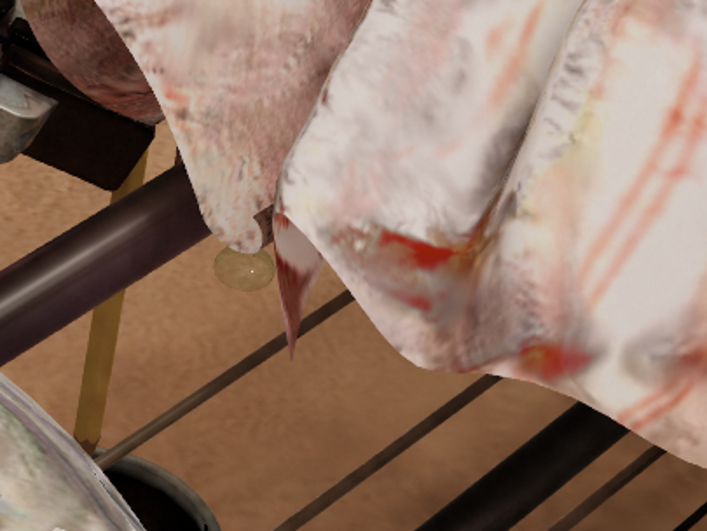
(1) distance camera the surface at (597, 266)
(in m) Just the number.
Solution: 0.460
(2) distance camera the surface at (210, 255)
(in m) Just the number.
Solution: 1.018
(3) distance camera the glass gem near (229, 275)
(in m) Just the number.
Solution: 1.005
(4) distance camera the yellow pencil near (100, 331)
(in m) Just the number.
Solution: 0.739
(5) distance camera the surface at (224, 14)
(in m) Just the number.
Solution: 0.535
